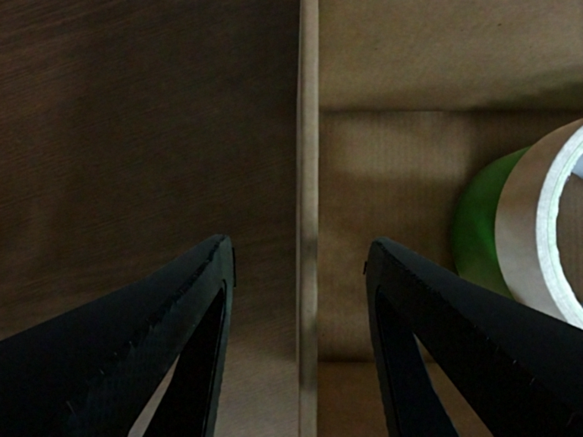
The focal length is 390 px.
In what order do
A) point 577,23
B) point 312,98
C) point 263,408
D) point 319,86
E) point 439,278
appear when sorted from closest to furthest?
point 439,278, point 312,98, point 577,23, point 319,86, point 263,408

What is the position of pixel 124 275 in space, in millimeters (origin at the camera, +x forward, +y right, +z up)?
(197, -85, -29)

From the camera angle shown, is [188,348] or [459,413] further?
[459,413]

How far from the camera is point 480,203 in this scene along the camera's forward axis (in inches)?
6.66

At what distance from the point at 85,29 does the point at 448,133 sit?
0.197 m

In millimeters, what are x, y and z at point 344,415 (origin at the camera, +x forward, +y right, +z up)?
(133, 18, -68)

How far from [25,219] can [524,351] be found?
227 millimetres

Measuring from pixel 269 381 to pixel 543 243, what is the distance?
0.137 meters

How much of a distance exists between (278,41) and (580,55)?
13.3 centimetres

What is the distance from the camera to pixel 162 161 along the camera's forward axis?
0.201 m

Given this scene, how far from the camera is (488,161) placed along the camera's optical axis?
197 mm

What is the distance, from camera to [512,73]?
15.6cm

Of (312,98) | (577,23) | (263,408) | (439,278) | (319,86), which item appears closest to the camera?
(439,278)

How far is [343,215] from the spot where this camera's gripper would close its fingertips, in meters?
0.099

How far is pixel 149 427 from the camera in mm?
74

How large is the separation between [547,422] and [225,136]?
18.7 centimetres

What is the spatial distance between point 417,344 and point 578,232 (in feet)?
0.533

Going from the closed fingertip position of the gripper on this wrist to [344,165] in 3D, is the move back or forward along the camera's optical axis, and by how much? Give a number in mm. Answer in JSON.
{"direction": "forward", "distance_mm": 97}

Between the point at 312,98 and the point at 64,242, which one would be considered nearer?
the point at 312,98

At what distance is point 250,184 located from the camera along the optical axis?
0.200 m

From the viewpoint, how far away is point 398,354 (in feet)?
0.271

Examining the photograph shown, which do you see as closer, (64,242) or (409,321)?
(409,321)

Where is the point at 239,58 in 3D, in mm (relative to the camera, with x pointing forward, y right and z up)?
(204, -27, 84)

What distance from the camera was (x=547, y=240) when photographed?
0.396 ft

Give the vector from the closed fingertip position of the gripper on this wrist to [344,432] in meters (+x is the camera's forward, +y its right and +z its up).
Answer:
(0.021, 0.014, -0.057)

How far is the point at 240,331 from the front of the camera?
0.195m

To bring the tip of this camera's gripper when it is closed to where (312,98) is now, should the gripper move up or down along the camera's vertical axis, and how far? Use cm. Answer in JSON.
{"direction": "up", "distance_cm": 4.1}
